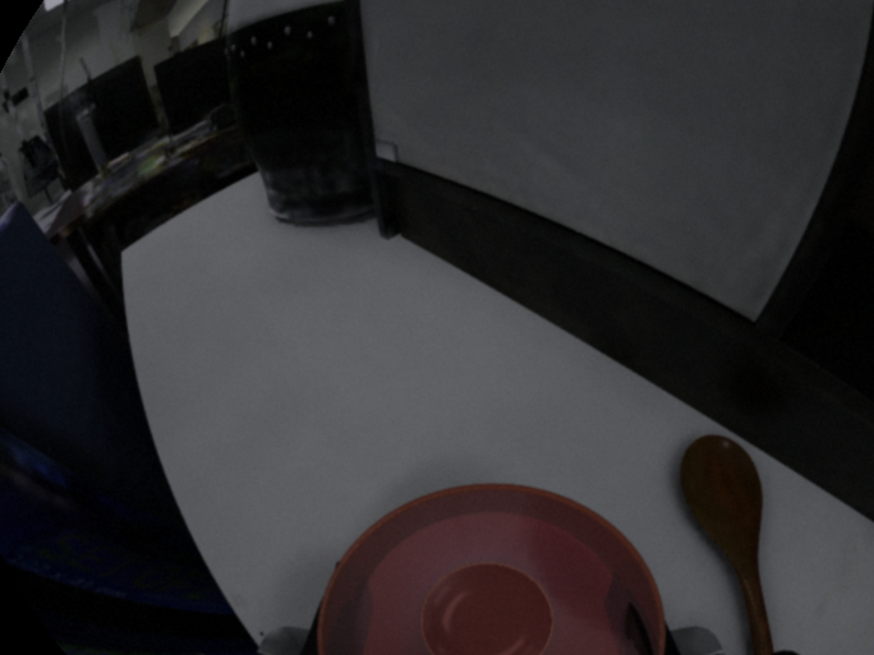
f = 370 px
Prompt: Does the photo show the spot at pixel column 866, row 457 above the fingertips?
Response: Yes.

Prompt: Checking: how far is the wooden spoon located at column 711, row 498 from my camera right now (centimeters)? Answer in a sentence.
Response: Looking through the camera, the wooden spoon is about 15.4cm away.

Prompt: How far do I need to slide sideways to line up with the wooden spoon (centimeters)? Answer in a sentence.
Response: I need to move sideways to line up with the wooden spoon, and the move is 11.6cm right.

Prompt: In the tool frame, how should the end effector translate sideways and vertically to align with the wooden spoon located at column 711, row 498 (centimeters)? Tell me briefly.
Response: It's 11.6cm right and 2.9cm down in the gripper's frame.

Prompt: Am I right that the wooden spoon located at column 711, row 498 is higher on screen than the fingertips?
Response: Yes.

